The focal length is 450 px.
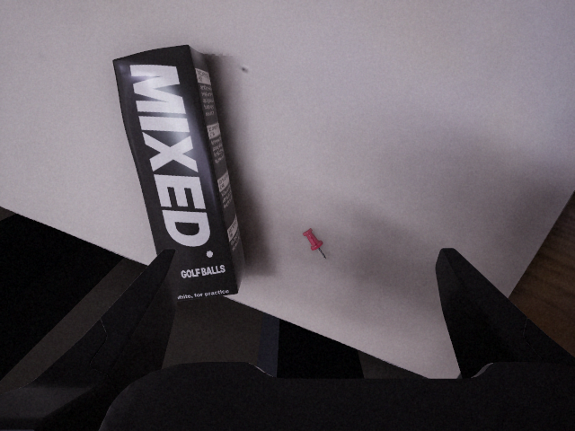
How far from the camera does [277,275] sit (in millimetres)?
297

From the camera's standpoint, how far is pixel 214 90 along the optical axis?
0.261 metres

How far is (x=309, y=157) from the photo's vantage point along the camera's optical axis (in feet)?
0.895

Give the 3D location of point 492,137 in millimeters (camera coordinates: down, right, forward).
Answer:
(-47, 124, 270)

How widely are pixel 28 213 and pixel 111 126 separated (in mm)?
82

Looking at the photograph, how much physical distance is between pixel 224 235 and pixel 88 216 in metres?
0.103

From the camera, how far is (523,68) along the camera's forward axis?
260 millimetres

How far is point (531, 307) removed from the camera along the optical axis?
0.317m

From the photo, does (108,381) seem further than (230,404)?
Yes

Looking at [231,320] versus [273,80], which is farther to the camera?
[231,320]

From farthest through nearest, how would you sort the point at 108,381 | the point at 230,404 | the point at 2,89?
the point at 2,89
the point at 108,381
the point at 230,404

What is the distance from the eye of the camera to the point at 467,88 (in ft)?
0.862

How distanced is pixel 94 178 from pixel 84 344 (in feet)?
0.628

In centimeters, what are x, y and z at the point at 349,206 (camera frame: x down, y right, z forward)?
(-0.6, 3.9, 28.2)

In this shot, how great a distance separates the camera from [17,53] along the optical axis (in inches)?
10.15

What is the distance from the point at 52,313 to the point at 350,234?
64.0cm

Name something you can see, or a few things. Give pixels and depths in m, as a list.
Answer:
- black box [176,215]: 0.241 m

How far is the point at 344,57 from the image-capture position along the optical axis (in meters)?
0.257
